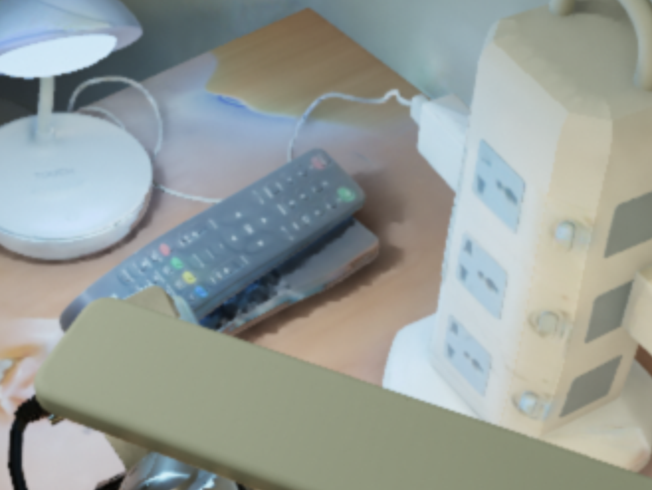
[request] Between the dark grey remote near <234, 252> and the white power strip tower near <581, 235>, which is at greater depth?
[reply] dark grey remote
[request] farther from camera: the gooseneck lamp near <32, 179> or the folding desk lamp near <458, 485>?
[reply] gooseneck lamp
[request] What depth would a depth sensor at the camera report for point <448, 243>, in inches? Leave out the unit.
[reply] 27.0
[request] Which is farther away in this picture, point <163, 360> or point <343, 241>?
[reply] point <343, 241>
[request] the depth at point <234, 286>, in inches? Leave out the unit.
[reply] 30.8
[request] Tell me how far into the scene point <153, 314> sits, measured from the camera. Give it in inches. Leave out the unit.
[reply] 14.6
